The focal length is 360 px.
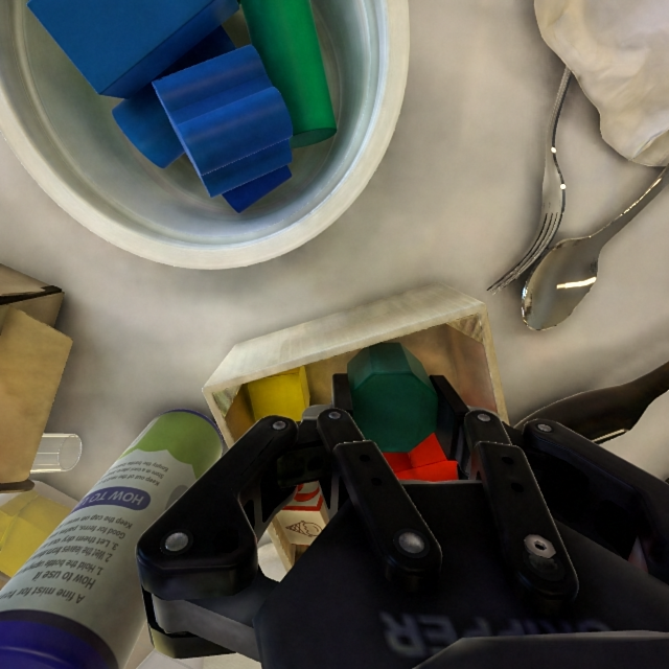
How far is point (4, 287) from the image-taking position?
0.574 ft

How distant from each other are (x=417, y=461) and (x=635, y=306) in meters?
0.165

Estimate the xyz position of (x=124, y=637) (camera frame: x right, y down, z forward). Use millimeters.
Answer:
(-71, 102, 121)

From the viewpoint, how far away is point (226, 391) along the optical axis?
0.163 m

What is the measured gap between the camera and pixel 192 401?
9.13 inches

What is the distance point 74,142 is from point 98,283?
0.083 metres

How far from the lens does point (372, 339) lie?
0.157 m

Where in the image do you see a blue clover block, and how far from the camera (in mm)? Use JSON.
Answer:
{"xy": [250, 140], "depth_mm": 134}

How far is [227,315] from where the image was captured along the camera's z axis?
0.710 feet

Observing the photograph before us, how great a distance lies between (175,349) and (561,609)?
0.701 ft

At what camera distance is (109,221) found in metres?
0.142

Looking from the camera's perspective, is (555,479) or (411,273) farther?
(411,273)

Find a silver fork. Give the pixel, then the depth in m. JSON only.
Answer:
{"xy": [555, 198], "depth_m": 0.187}

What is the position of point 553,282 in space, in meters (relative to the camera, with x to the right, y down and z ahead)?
(0.129, -0.031, 0.212)

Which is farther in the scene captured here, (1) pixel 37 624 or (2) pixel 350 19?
(2) pixel 350 19

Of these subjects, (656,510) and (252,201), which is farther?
(252,201)

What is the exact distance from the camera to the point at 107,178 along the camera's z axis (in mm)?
156

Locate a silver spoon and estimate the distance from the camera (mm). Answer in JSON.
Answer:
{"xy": [543, 299], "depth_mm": 210}

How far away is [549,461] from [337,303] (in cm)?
13.5

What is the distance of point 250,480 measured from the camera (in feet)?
0.311
